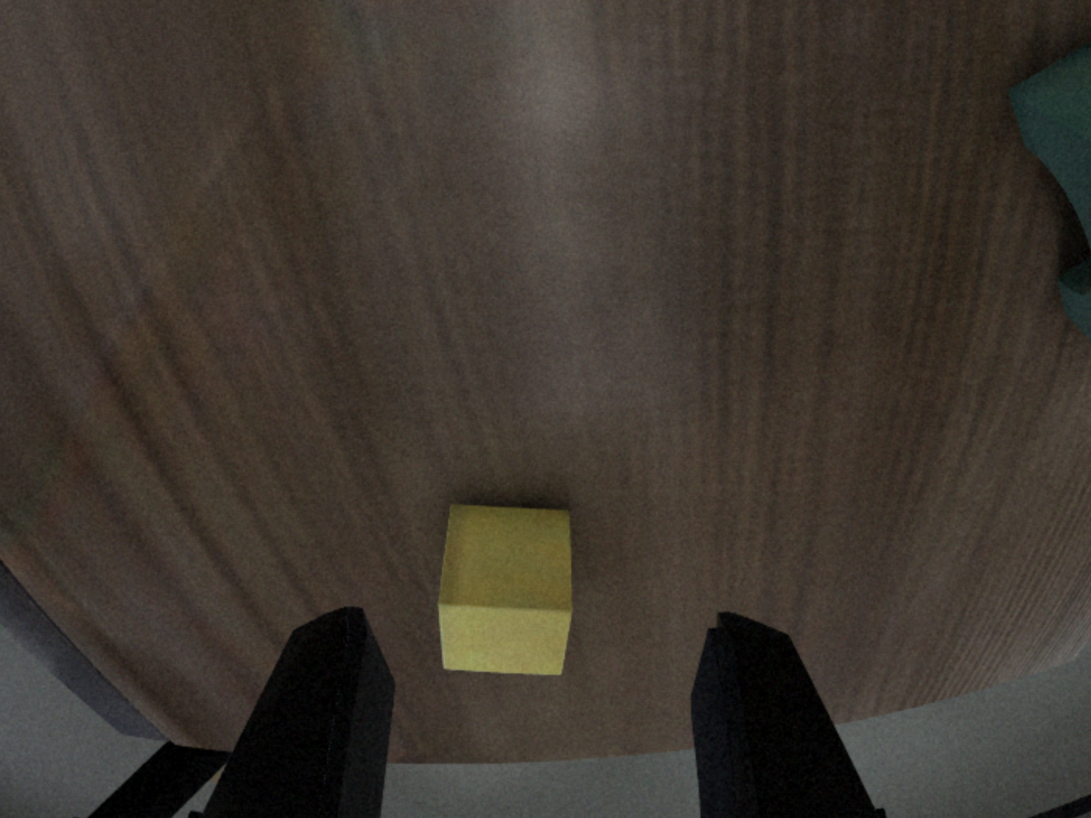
**Question:** What's the yellow block at (525,577)'s width? Report lengths in cm. Digits only.
**Answer:** 2.8

**Question:** I need to know which is nearer the camera, the yellow block at (525,577) or the green arch block at (1066,103).
**Answer:** green arch block

